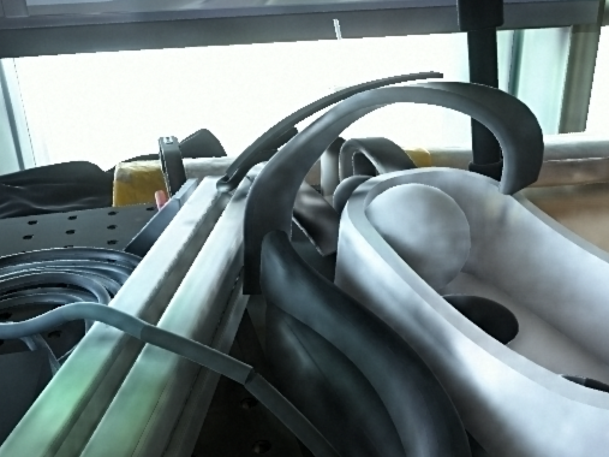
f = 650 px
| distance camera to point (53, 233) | 0.41 m |
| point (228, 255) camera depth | 0.28 m |
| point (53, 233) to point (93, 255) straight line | 0.08 m |
